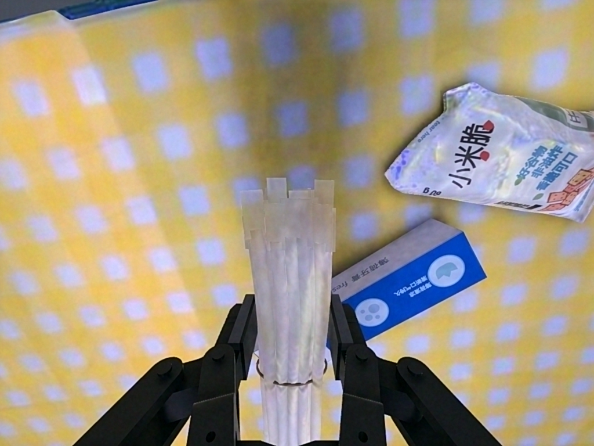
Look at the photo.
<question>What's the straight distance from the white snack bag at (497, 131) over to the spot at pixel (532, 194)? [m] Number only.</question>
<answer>0.062</answer>
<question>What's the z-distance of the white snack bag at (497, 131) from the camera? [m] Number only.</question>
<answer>0.167</answer>
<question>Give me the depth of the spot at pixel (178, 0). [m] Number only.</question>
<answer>0.169</answer>
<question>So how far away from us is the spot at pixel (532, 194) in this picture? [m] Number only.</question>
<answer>0.181</answer>
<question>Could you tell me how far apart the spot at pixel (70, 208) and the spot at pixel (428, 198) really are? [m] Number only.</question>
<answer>0.347</answer>
